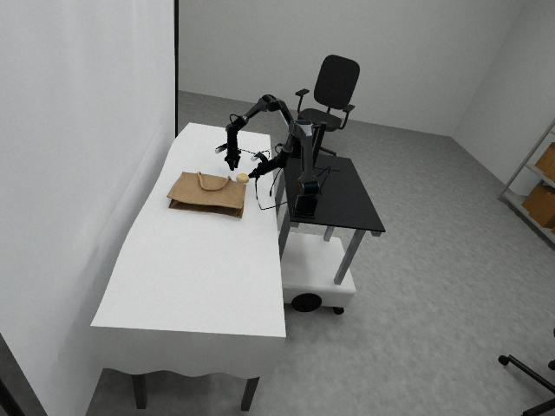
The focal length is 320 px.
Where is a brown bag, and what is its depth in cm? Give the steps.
Location: (205, 197)
Opposite edges: (170, 188), (244, 198)
Size in pixels = sqrt((244 - 170)**2 + (198 - 188)**2) = 75 px
Physical size ~ 36.5 cm
Depth = focal length * physical size / size in pixels = 320 * 36.5 / 75 = 155.7 cm
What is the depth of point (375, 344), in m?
2.026
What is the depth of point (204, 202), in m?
1.555
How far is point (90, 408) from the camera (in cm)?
147.1
